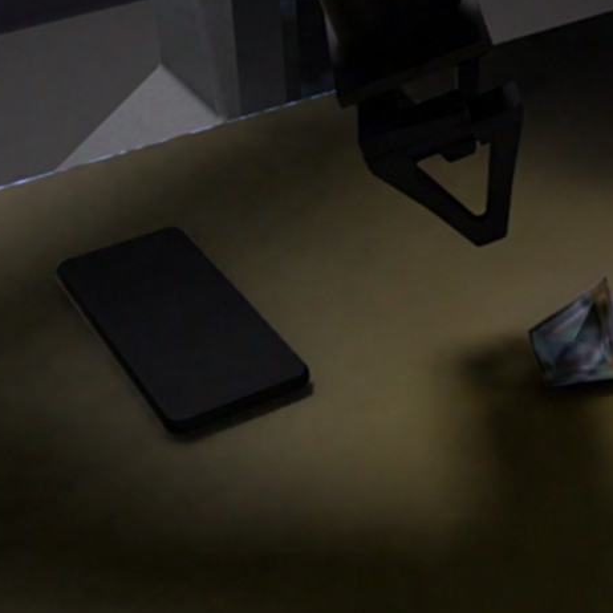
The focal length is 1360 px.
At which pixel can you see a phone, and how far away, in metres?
[178, 368], 0.659 metres

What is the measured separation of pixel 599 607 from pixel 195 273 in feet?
0.951

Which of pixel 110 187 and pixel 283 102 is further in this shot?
pixel 283 102

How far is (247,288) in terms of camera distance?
28.60 inches

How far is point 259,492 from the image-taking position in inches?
23.59

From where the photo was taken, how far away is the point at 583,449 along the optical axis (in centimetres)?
61.1

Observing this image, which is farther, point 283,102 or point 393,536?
point 283,102

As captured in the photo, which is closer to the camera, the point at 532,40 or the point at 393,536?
the point at 393,536

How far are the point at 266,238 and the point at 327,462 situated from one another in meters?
0.190

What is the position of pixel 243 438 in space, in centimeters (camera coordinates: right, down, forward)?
(-2.9, 6.1, 62.9)

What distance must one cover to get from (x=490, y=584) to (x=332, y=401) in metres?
0.134

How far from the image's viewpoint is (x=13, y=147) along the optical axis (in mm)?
2408

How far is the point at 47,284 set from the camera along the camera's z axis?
73.9cm

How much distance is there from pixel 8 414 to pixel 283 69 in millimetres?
621

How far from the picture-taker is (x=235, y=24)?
4.157ft

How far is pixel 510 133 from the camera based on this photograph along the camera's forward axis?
55.0 cm

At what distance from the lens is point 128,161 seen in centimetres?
84.5

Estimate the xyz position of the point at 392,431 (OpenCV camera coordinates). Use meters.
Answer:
(0.039, 0.058, 0.627)
